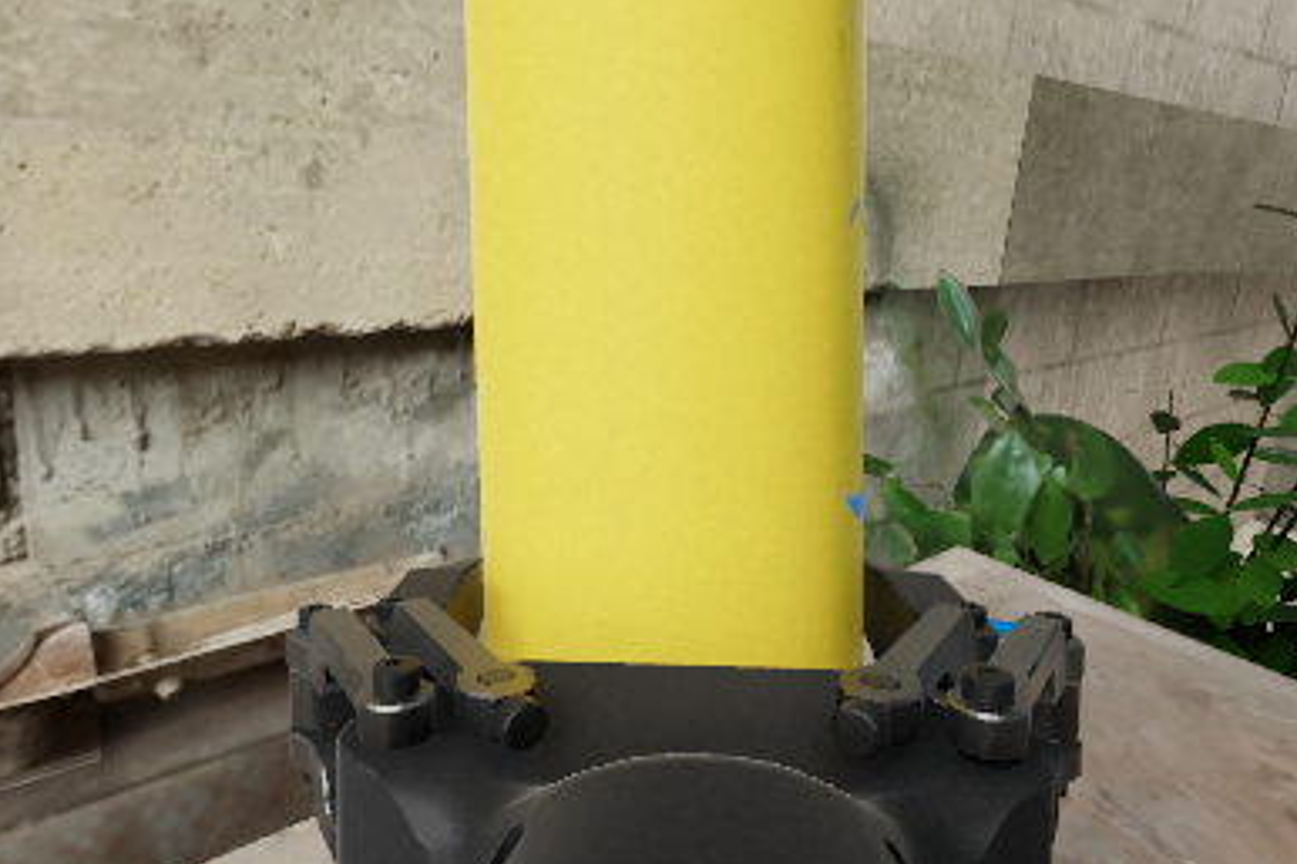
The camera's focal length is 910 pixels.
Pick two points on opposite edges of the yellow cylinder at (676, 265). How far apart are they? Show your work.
Real span ≈ 8.1 cm
Opposite edges: (473, 265), (862, 265)
Span in the image = 862 − 473 = 389 px
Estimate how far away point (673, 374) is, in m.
0.169
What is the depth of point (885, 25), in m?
1.166
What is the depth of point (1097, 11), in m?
1.483
